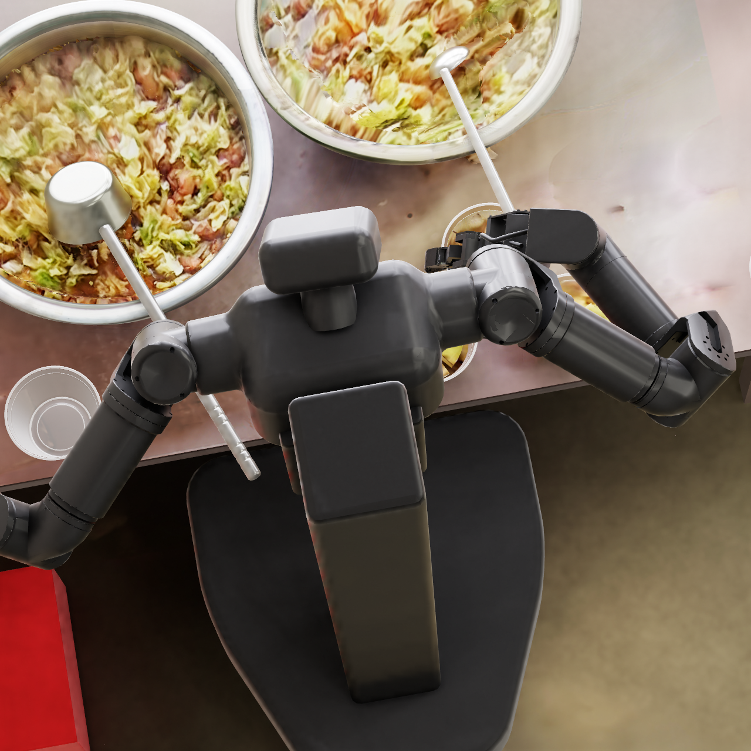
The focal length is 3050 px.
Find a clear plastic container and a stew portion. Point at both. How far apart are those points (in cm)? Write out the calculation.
Clear plastic container: at (58, 413), depth ≈ 465.4 cm
Stew portion: at (213, 216), depth ≈ 463.8 cm
Offset in the image plane ≈ 38.2 cm
Depth offset = 465.4 - 463.8 = 1.6 cm
Distance = √(offset in the image plane² + depth offset²) = √(38.2² + 1.6²) = 38.2 cm
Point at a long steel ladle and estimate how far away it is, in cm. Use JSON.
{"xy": [72, 190], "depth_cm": 456.2}
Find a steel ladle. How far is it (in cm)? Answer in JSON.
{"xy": [445, 61], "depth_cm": 460.9}
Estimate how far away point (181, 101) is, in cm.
469.6
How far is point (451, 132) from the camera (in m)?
4.620
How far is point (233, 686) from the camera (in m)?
5.270
